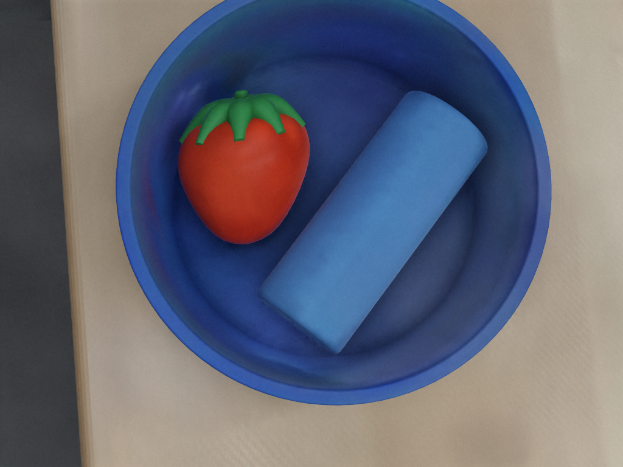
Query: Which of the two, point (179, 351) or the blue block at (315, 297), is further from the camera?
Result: Point (179, 351).
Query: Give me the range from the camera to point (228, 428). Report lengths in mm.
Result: 347 mm.
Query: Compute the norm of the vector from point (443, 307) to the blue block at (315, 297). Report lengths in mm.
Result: 52 mm.
